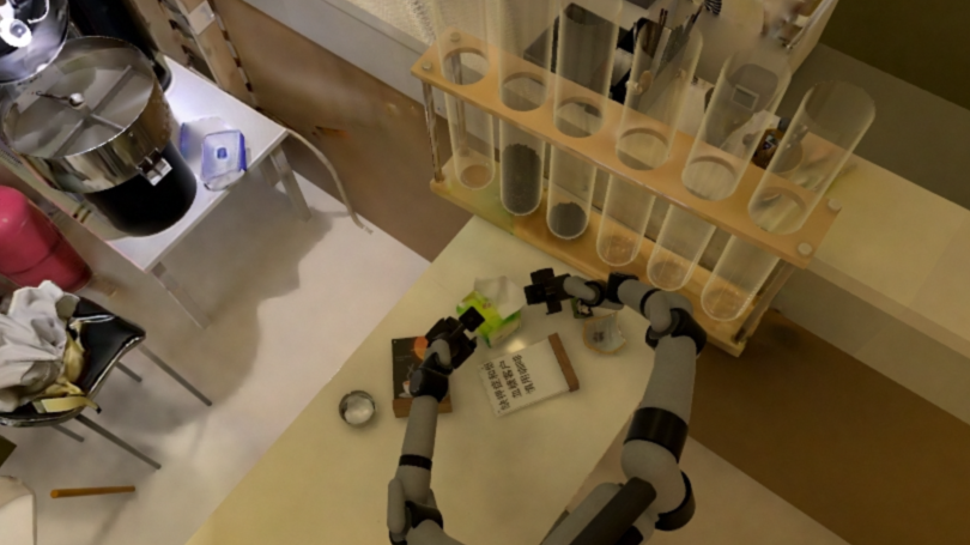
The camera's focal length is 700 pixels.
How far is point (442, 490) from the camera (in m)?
1.52
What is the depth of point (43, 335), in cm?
203.1
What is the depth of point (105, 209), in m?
2.23
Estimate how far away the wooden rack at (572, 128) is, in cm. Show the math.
True size: about 85.4 cm
Edge pixels: (414, 63), (826, 233)
Size in pixels = sqrt((826 - 414)^2 + (233 - 63)^2) = 446 px
Distance from the camera = focal length * true size / size in pixels = 700 * 85.4 / 446 = 134.0 cm
